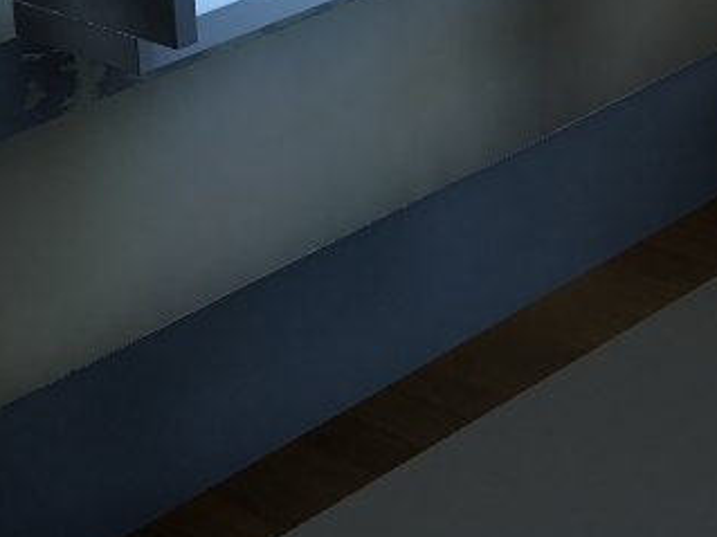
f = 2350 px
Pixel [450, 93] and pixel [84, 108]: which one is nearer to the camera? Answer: pixel [84, 108]
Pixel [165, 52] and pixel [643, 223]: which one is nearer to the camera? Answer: pixel [165, 52]
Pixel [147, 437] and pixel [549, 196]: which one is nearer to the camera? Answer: pixel [147, 437]
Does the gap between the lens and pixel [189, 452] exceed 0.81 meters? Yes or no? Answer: yes
